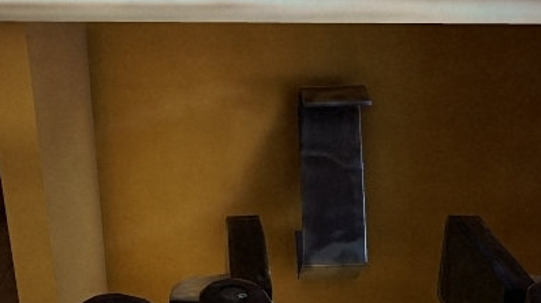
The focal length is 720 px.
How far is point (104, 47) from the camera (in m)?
0.287
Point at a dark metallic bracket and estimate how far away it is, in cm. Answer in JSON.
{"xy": [336, 153], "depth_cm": 28.8}
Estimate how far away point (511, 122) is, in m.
0.297
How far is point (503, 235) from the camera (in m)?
0.320
